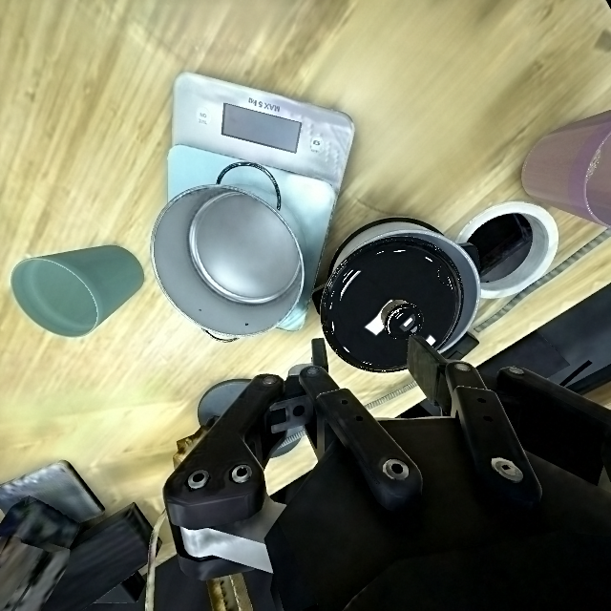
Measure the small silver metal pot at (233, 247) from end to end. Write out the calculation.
Real size: about 12.0 cm
Endpoints: (192, 188), (272, 329)
Size in pixels = sqrt((272 - 192)^2 + (329 - 188)^2) = 162 px
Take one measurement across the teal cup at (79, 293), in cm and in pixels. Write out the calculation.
Real size: about 7.5 cm
Endpoints: (72, 251), (87, 335)
Size in pixels = sqrt((87 - 72)^2 + (335 - 251)^2) = 85 px
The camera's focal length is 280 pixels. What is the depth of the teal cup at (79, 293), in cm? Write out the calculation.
Depth = focal length * real size / size in pixels = 280 * 7.5 / 85 = 24.7 cm
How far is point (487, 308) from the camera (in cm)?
29.4
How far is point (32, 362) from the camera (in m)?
0.386
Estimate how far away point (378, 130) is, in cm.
23.5
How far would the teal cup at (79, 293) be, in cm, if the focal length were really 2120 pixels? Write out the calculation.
Depth = focal length * real size / size in pixels = 2120 * 7.5 / 85 = 187.1 cm
